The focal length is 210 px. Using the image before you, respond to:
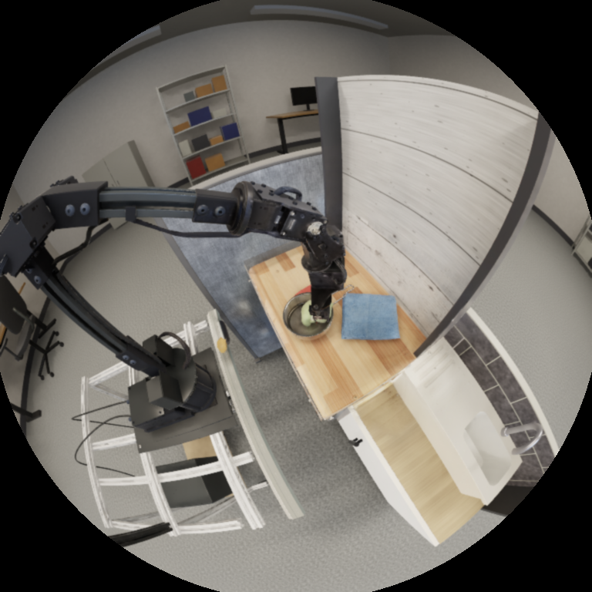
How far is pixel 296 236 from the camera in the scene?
0.201 metres

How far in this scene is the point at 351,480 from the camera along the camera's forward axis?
61.3 centimetres

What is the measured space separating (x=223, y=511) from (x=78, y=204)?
1149mm

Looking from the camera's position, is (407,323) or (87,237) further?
(407,323)

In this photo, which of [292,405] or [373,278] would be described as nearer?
[373,278]

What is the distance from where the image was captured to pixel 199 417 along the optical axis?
314 mm

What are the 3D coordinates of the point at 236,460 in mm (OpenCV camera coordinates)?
(-108, 298, 289)

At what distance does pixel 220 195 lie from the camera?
14.7 centimetres

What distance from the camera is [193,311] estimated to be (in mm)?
1250

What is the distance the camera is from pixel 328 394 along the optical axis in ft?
1.081

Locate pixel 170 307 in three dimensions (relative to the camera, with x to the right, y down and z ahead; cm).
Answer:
(-87.7, 8.4, 129.4)

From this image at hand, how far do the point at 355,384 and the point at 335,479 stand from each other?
26.65 inches

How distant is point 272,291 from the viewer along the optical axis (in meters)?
0.479

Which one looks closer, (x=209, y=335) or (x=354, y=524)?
(x=354, y=524)

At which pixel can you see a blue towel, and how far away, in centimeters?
(368, 314), 40.2 centimeters

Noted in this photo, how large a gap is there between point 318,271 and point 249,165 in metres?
0.331

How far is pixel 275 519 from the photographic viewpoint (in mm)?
525

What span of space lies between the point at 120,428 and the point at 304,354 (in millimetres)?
1360
